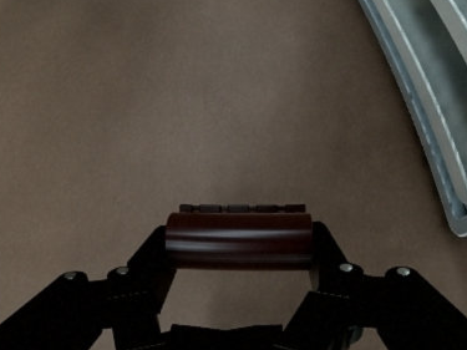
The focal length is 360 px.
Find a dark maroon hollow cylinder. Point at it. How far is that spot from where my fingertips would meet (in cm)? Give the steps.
Where the fingertips would meet: at (241, 241), depth ~ 16.3 cm
Dark maroon hollow cylinder: at (191, 232), depth ~ 14.3 cm
Ahead = object depth - fingertip depth = 14.3 - 16.3 = -2.0 cm
Right of the fingertips ~ -2.0 cm
Down from the fingertips ~ -1.0 cm
Straight-line distance = sqrt(ahead**2 + right**2 + down**2) = sqrt((-2.0)**2 + (-2.0)**2 + (-1.0)**2) = 3.0 cm
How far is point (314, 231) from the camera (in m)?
0.14
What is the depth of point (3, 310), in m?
0.22
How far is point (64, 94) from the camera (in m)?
0.29
